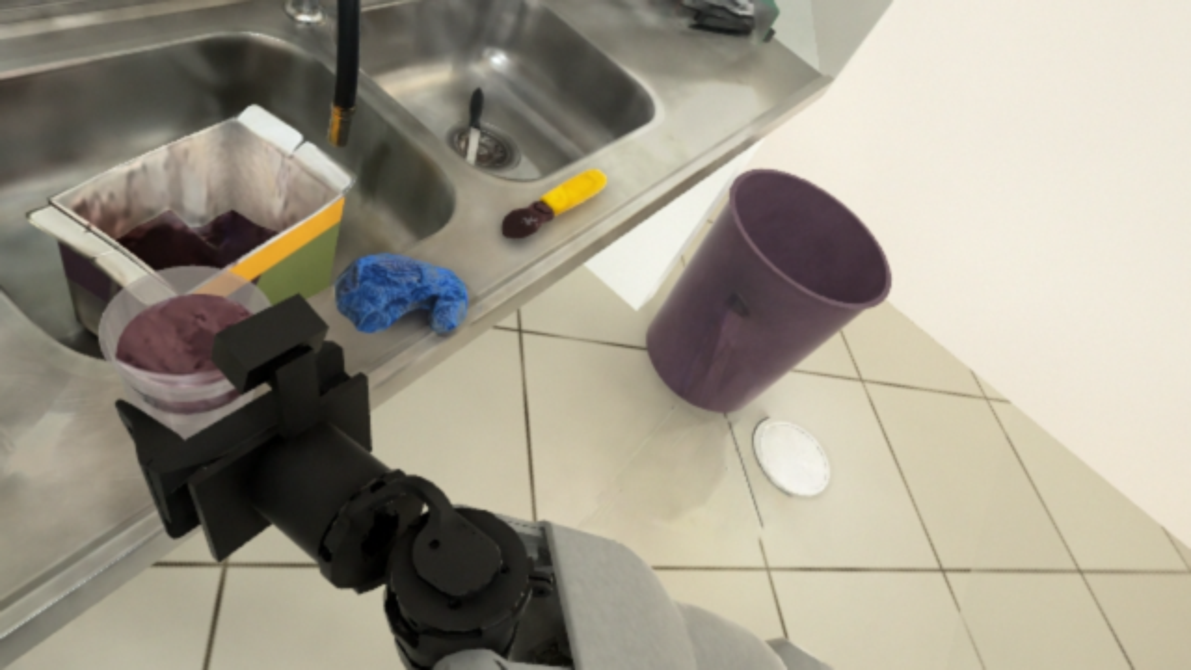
When the white round lid near (795, 455) and the purple bin near (778, 300) are compared by camera distance, the farther is the white round lid.
The estimated width of the purple bin near (778, 300) is 38.2 centimetres.
Relative to the camera, the yellow-handled scraper near (533, 222) sits at a depth of 76.6 centimetres.
